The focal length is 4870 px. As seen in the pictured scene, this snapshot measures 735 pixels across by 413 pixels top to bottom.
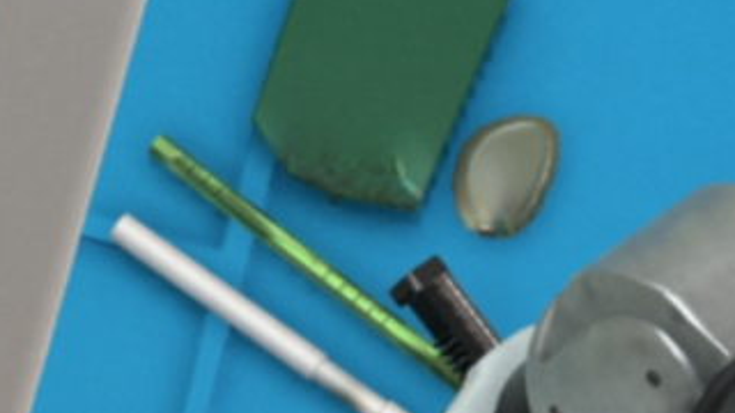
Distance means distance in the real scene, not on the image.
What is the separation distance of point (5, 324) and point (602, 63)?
2.332 feet

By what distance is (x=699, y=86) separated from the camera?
4.421 feet

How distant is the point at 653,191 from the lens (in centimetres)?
133.9

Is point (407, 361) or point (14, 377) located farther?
point (407, 361)

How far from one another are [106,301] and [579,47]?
149mm

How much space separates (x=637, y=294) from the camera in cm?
106.2

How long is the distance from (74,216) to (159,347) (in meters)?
0.673

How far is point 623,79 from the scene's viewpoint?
134.7cm

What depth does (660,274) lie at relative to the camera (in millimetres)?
1061

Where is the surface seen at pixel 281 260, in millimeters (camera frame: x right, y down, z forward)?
(-24, 15, 1331)

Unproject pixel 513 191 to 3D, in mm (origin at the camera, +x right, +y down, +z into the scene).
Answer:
(40, -4, 1335)

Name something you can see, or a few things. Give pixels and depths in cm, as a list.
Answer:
- craft knife [207, 283]: 132.0 cm
- green angular block [357, 8]: 133.8 cm

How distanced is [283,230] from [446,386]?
6.2 centimetres

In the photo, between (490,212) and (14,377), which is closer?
(14,377)

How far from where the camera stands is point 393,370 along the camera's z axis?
1324mm

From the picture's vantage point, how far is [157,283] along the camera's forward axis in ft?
4.364

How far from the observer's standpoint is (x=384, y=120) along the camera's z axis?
1330 mm
